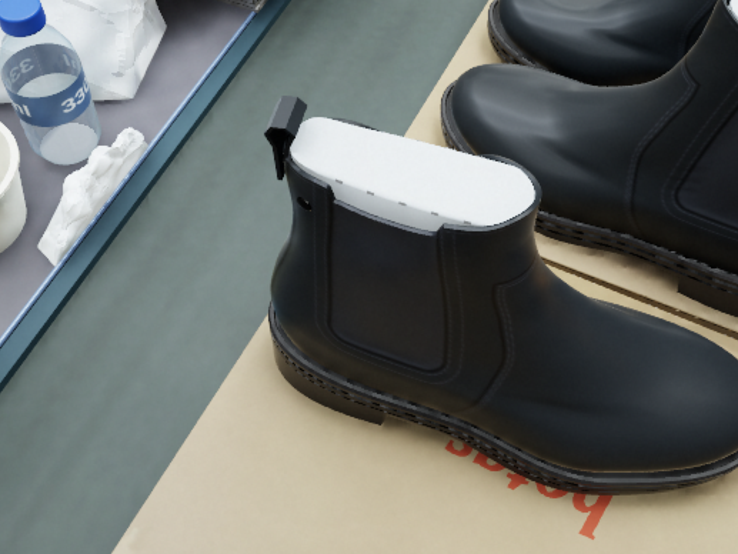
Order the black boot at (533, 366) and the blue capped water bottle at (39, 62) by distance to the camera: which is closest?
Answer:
black boot
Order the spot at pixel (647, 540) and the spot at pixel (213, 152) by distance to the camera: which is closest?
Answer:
spot at pixel (647, 540)
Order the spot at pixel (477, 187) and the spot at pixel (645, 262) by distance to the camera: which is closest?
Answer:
spot at pixel (477, 187)
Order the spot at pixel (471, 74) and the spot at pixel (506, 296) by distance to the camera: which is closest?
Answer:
spot at pixel (506, 296)
